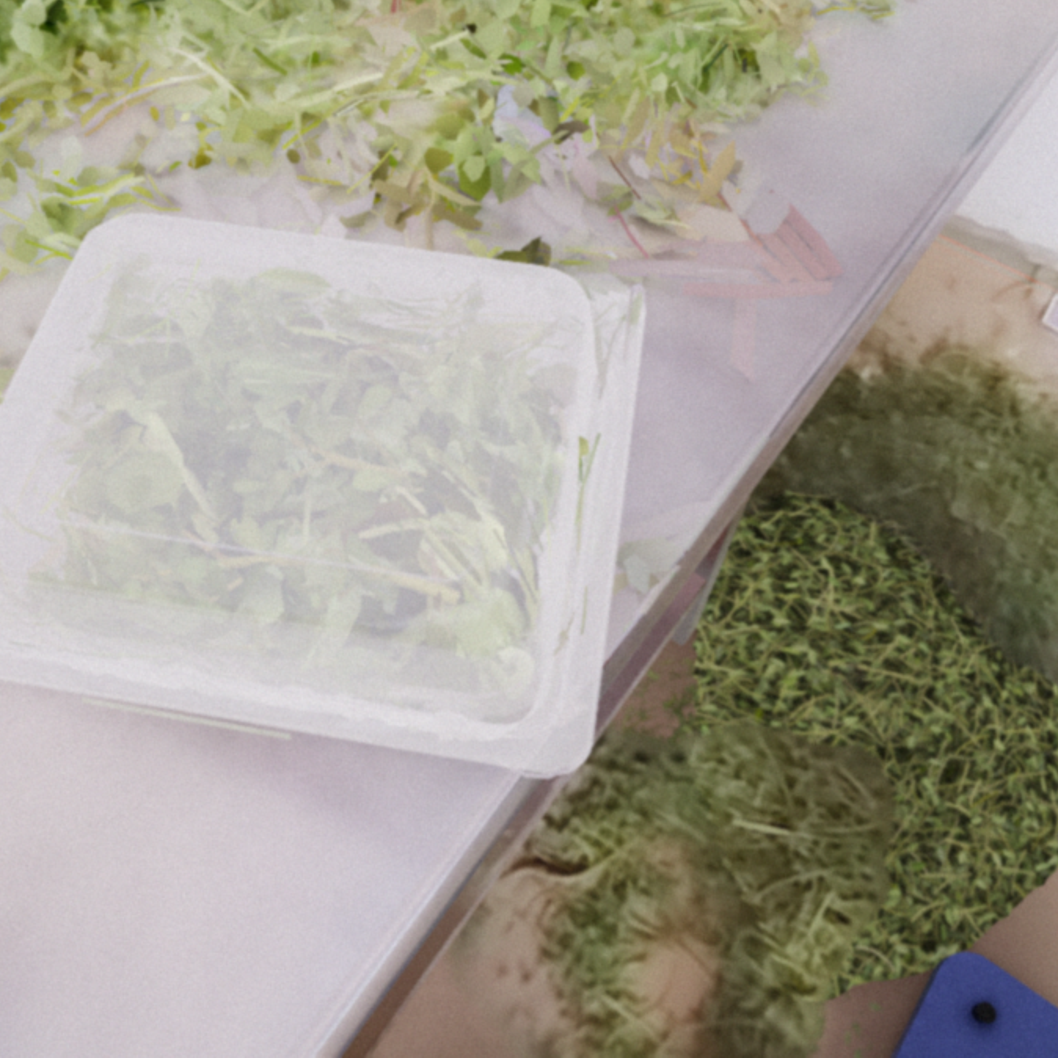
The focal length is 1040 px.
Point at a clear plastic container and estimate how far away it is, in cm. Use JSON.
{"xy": [368, 580], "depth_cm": 17.6}
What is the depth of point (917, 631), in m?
1.00
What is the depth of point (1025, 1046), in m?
0.84
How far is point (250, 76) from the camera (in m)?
0.33
